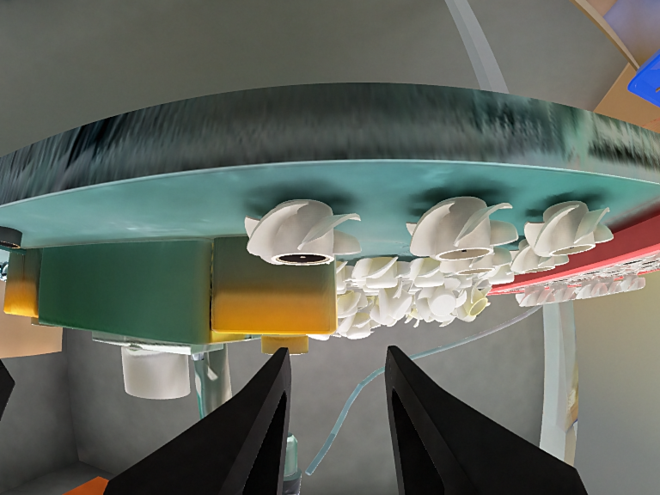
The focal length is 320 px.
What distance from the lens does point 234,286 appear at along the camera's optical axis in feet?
0.53

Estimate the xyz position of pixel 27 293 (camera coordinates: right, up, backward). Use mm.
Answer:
(-245, -37, -171)

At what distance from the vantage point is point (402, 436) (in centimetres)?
8.3

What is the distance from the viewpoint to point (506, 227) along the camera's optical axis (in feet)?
0.37

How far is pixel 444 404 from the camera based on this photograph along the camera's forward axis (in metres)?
0.06

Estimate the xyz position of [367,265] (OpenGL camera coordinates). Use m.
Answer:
(0.028, -0.013, -0.232)

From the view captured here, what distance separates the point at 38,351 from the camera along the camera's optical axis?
0.35 m

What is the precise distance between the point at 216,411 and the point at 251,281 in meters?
0.10

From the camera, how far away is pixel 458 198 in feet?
0.38

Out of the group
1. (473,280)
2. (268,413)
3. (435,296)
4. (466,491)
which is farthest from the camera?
(473,280)

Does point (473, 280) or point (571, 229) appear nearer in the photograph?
point (571, 229)

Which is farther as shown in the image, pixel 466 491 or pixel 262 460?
pixel 262 460

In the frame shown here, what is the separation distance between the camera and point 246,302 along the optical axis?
0.525 feet

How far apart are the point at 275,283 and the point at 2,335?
0.49 meters

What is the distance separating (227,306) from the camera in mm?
160

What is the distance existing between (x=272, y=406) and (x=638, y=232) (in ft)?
0.75

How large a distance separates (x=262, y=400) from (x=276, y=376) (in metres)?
0.01

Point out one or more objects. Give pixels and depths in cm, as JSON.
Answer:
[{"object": "heaped impeller", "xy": [442, 303], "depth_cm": 25.6}, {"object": "white impeller", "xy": [285, 230], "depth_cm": 11.4}, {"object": "pneumatic press hose", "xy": [320, 455], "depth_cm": 33.6}]
